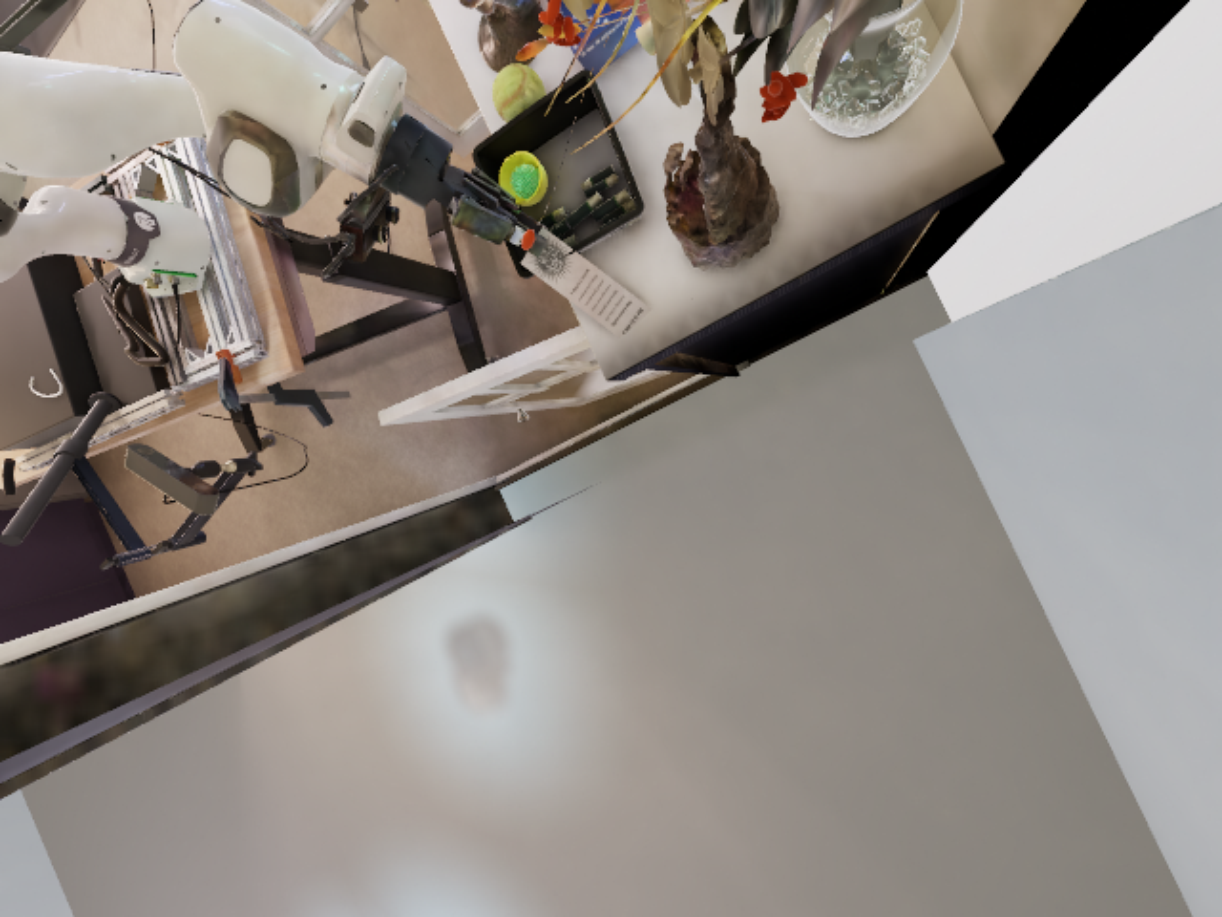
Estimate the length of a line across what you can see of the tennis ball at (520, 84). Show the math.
Actual size ≈ 5.9 cm
Edges: (494, 103), (536, 73)
Size in pixels = √((536 - 494)² + (103 - 73)²) = 52 px
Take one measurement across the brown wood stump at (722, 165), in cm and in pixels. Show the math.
Actual size ≈ 9.5 cm
Edges: (664, 186), (759, 153)
Size in pixels = √((759 - 664)² + (186 - 153)²) = 101 px
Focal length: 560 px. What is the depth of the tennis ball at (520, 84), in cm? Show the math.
Depth = focal length · actual size / size in pixels = 560 · 5.9 / 52 = 63.5 cm
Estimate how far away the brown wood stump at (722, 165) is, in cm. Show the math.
Depth = focal length · actual size / size in pixels = 560 · 9.5 / 101 = 52.7 cm
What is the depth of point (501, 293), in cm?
192.6
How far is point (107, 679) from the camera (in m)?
0.92
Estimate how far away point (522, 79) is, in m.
0.63
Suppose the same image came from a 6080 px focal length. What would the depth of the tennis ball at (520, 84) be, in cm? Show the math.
Depth = focal length · actual size / size in pixels = 6080 · 5.9 / 52 = 689.8 cm
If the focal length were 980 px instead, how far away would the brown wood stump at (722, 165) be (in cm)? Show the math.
Depth = focal length · actual size / size in pixels = 980 · 9.5 / 101 = 92.2 cm
